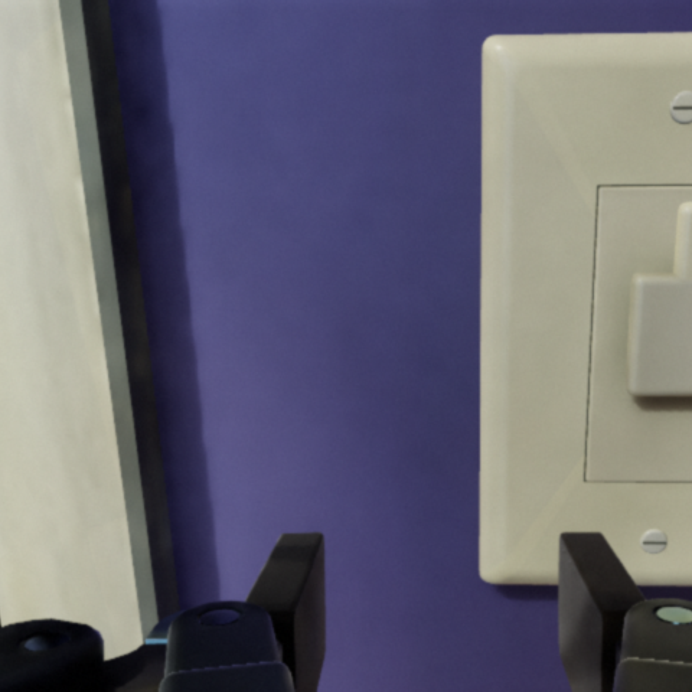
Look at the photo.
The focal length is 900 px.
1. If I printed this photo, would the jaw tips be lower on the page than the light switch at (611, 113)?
Yes.
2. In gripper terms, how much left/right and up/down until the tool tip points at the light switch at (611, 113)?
3.4 centimetres to the right and 8.4 centimetres up.
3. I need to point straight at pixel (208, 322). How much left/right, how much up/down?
5.2 centimetres to the left and 4.2 centimetres up.
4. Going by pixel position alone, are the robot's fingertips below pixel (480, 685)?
No.
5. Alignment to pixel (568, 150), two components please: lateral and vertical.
2.6 centimetres to the right and 7.7 centimetres up.
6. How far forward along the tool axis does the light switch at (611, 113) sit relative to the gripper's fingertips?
3.3 centimetres.
